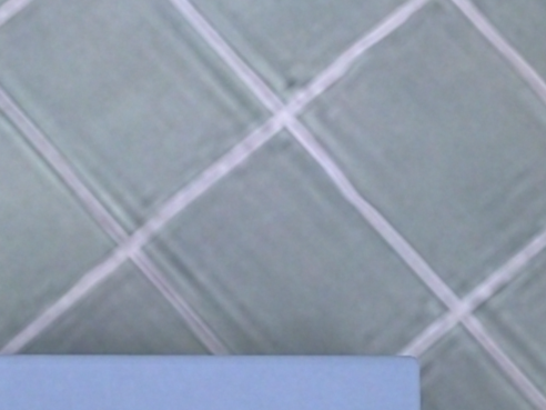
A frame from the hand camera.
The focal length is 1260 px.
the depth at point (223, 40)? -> Approximately 0.231 metres.
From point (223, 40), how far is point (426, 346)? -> Approximately 0.067 metres.
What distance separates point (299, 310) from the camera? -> Approximately 0.225 metres.
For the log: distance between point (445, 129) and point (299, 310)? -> Approximately 0.043 metres.
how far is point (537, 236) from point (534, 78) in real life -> Approximately 0.029 metres.
